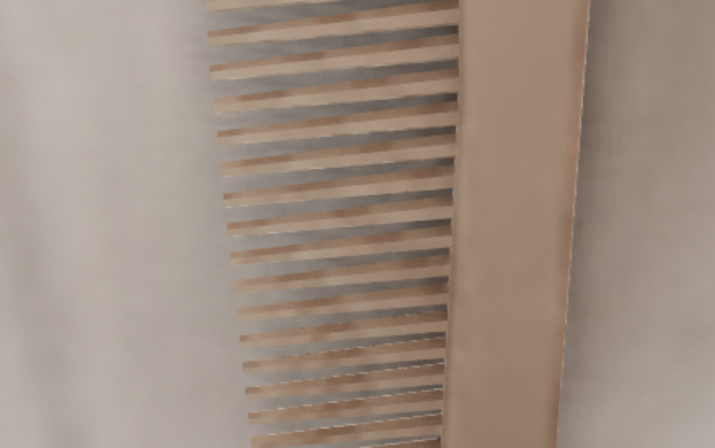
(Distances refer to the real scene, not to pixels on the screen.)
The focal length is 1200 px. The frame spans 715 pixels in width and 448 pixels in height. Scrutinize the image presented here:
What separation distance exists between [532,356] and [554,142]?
0.74 inches

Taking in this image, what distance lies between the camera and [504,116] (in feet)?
0.286

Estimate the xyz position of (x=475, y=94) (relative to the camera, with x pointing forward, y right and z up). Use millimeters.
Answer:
(86, 9, 9)

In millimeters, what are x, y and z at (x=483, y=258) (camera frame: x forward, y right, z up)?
(92, 10, -3)

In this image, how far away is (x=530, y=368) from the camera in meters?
0.097

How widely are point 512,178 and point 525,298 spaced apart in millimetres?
11

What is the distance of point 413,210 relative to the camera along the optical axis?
0.092m

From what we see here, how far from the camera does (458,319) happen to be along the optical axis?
95 mm

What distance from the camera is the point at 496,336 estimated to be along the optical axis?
0.314 ft

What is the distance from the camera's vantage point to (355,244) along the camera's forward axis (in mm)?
94

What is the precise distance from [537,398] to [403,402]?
0.037ft

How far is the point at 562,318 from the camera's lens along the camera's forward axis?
95mm

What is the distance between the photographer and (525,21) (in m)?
0.084

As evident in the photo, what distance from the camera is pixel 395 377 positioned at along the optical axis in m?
0.099

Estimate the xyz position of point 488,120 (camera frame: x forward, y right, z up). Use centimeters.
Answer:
(8.7, 1.0, 0.8)
